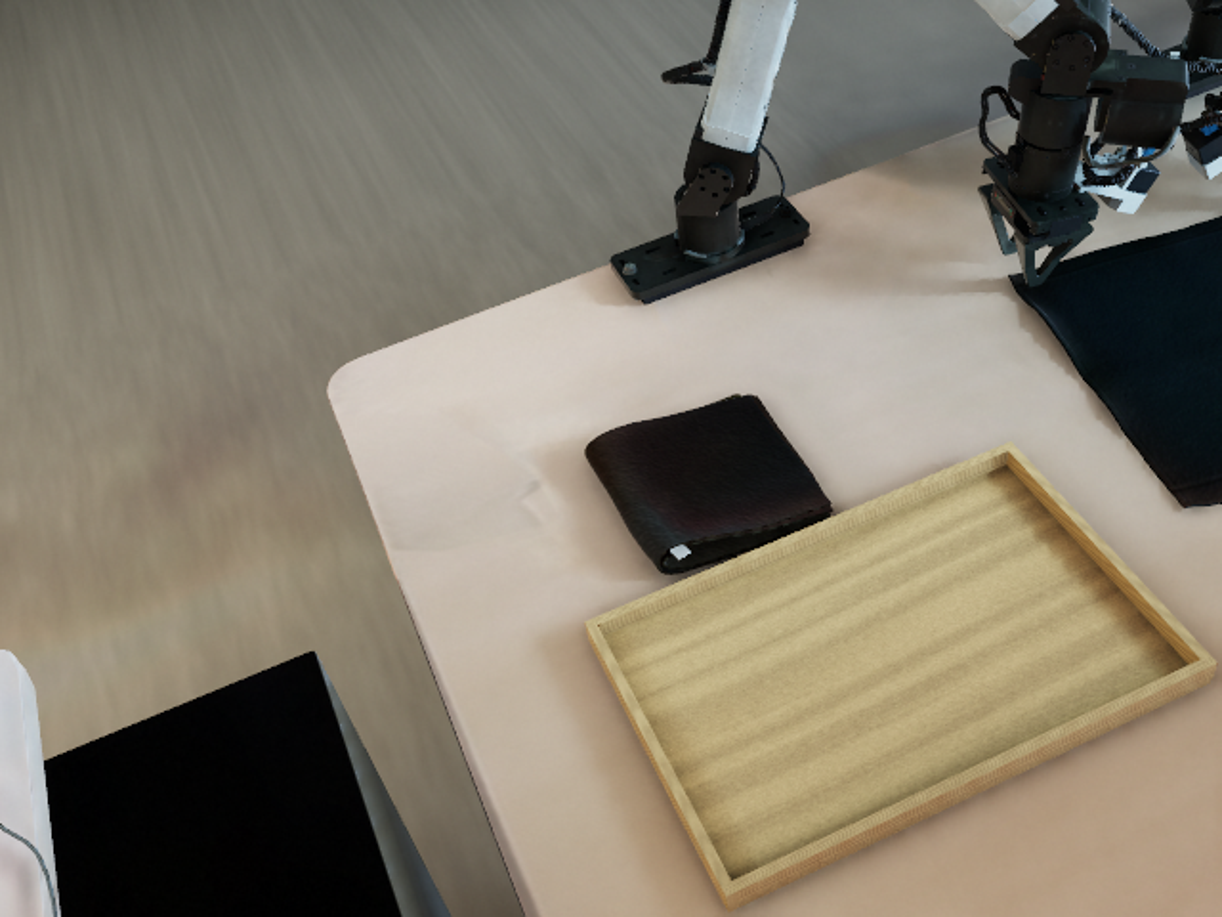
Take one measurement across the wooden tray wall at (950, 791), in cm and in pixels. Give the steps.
True size ≈ 38.0 cm
Edges: (737, 893), (1215, 667)
Size in the image = sqrt((1215 - 737)^2 + (893 - 667)^2) = 529 px
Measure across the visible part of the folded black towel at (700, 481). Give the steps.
True size ≈ 16.4 cm
Edges: (620, 515), (790, 444)
Size in the image = sqrt((790 - 620)^2 + (515 - 444)^2) = 184 px
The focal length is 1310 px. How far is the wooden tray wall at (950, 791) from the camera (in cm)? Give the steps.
Distance from the camera = focal length * true size / size in the image = 1310 * 38.0 / 529 = 94.1 cm
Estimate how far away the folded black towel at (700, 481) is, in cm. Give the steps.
Distance from the camera = focal length * true size / size in the image = 1310 * 16.4 / 184 = 116.8 cm
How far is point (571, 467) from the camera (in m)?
1.180
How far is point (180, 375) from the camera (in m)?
2.488
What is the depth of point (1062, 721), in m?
0.939
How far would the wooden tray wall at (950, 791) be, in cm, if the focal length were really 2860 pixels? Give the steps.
Distance from the camera = focal length * true size / size in the image = 2860 * 38.0 / 529 = 205.4 cm
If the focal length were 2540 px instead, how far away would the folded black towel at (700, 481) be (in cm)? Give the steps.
Distance from the camera = focal length * true size / size in the image = 2540 * 16.4 / 184 = 226.4 cm
